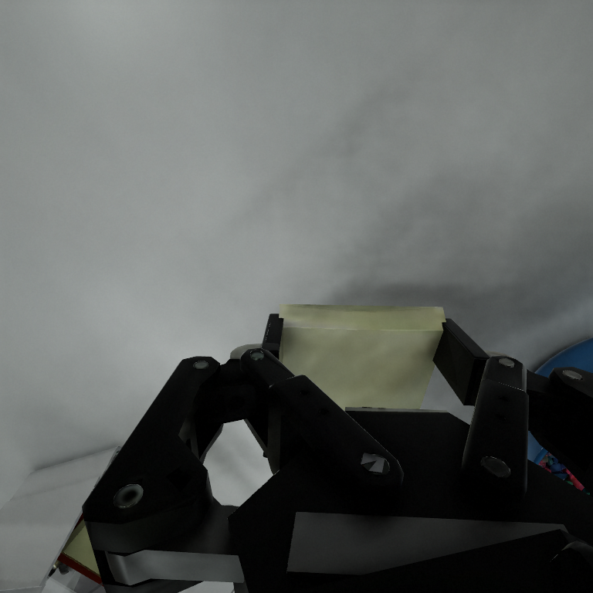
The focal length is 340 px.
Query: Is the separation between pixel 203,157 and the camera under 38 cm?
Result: Yes
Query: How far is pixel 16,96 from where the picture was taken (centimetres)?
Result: 17.5
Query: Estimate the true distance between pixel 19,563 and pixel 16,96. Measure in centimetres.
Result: 31.6
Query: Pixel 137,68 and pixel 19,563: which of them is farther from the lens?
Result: pixel 19,563
